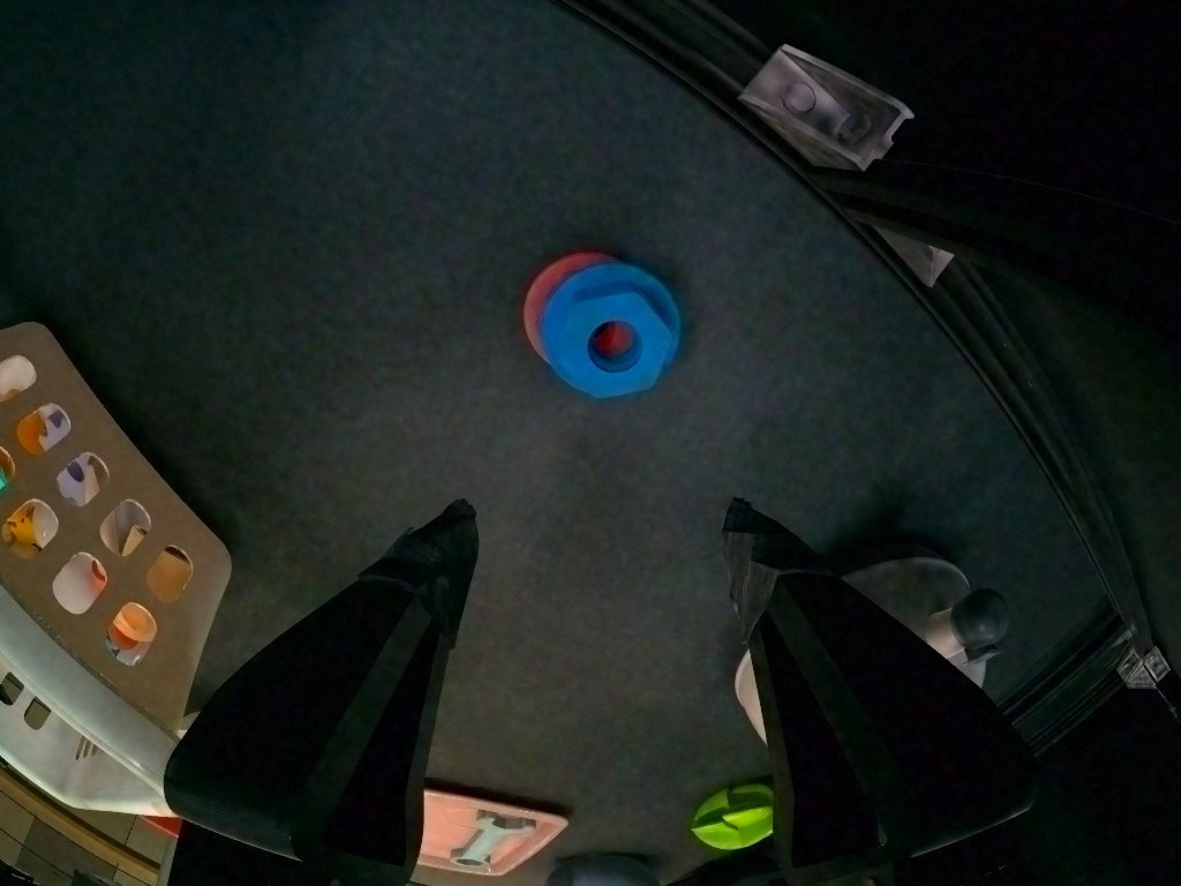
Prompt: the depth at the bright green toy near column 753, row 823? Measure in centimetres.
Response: About 29.1 cm

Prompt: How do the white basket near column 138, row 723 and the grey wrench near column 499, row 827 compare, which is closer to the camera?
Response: The white basket

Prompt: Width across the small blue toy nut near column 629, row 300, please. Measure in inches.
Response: About 1.3 in

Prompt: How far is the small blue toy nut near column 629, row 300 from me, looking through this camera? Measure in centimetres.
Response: About 11.4 cm

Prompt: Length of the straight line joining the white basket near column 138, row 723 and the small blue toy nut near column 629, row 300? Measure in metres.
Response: About 0.173 m

